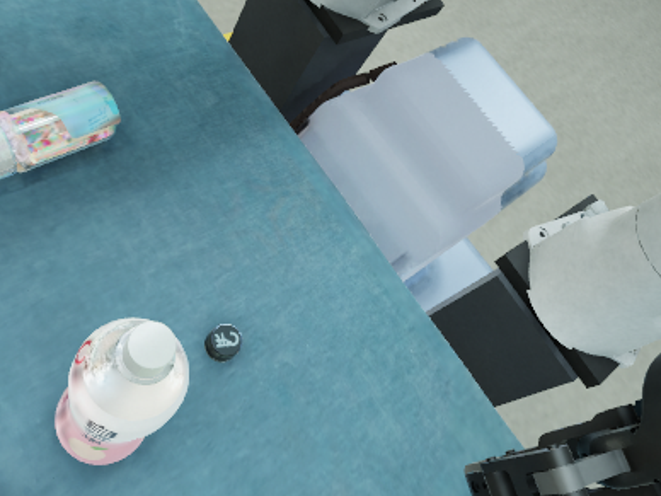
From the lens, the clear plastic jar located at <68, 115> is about 53 centimetres away.
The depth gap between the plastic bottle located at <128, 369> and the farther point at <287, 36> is 52 centimetres.
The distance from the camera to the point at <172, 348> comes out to 32 centimetres.
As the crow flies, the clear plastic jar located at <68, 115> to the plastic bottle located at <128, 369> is 30 centimetres.
